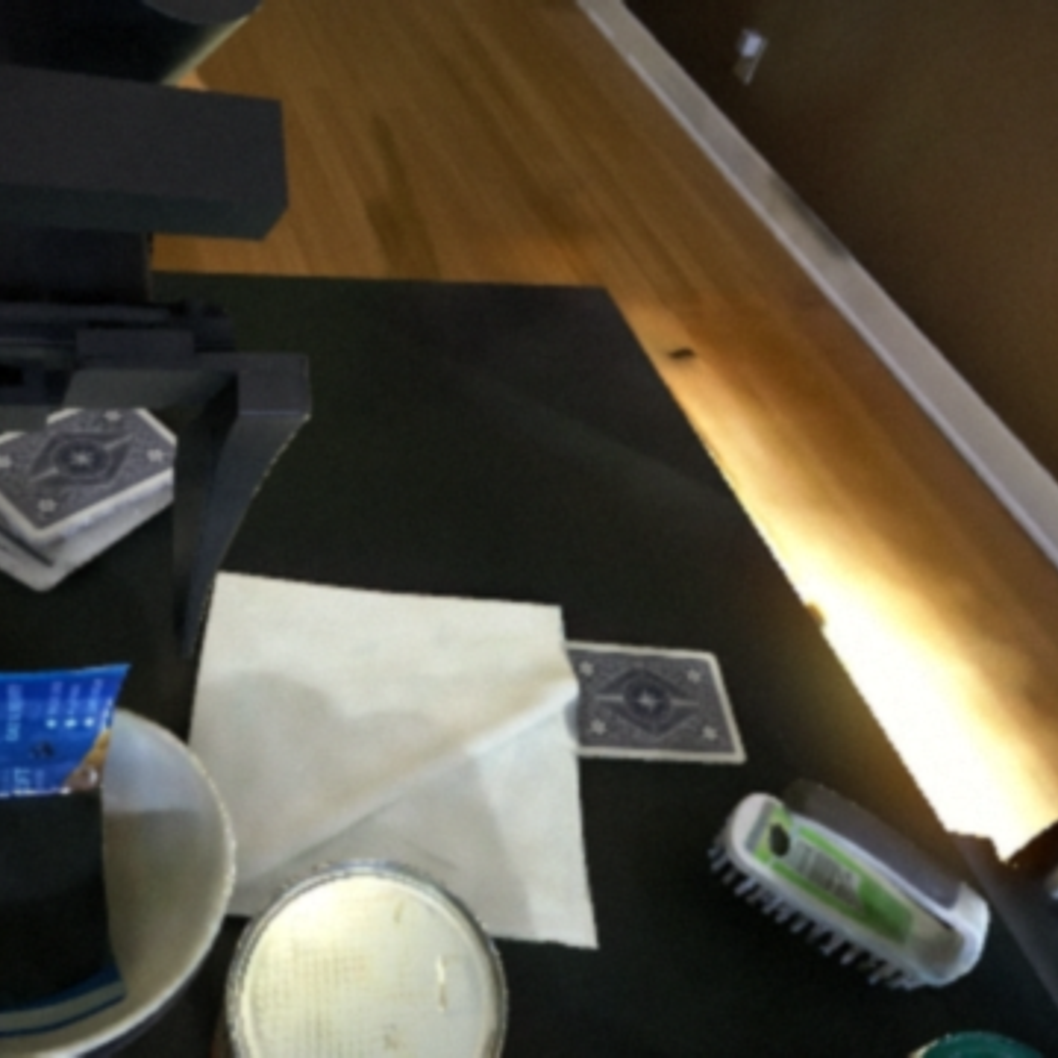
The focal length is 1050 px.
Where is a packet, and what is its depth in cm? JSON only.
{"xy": [7, 891], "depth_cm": 32.7}
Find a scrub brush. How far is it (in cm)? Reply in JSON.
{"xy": [777, 850], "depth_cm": 43.2}
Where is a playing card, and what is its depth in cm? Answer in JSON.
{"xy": [650, 712], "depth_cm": 49.6}
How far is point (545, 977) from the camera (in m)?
0.399
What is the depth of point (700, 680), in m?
0.518
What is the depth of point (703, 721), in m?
0.501
